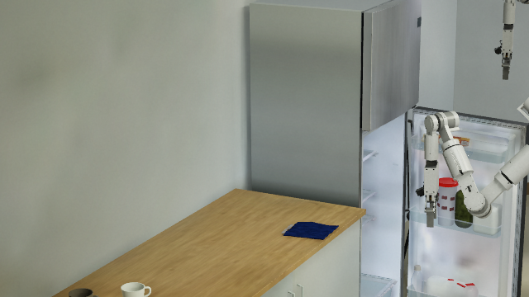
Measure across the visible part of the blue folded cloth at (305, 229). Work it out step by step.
Physical size ≈ 17.8 cm
Edge pixels: (287, 227), (331, 232)
Size in pixels = sqrt((331 - 287)^2 + (232 - 227)^2) = 44 px
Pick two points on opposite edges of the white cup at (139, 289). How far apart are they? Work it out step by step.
Physical size ≈ 10.2 cm
Edge pixels: (120, 289), (151, 289)
Size in pixels = 151 - 120 = 31 px
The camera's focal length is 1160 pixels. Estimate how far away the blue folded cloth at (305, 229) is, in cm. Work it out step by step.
Distance from the camera = focal length * physical size / size in pixels = 1160 * 17.8 / 44 = 469.3 cm
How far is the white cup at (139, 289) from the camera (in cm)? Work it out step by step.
Distance from the camera = focal length * physical size / size in pixels = 1160 * 10.2 / 31 = 381.7 cm
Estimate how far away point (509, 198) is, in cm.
495.0
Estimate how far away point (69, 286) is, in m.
3.998
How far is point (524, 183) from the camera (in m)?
4.948
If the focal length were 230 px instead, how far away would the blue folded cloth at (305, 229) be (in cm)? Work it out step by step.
Distance from the camera = focal length * physical size / size in pixels = 230 * 17.8 / 44 = 93.0 cm
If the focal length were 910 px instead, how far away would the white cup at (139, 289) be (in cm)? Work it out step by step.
Distance from the camera = focal length * physical size / size in pixels = 910 * 10.2 / 31 = 299.4 cm
